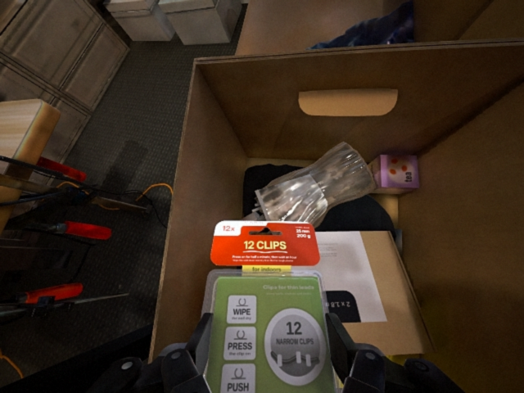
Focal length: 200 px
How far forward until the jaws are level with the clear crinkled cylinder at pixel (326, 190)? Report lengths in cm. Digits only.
15.3
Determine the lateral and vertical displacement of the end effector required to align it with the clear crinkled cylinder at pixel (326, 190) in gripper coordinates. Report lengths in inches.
right: 3.7 / up: 4.3
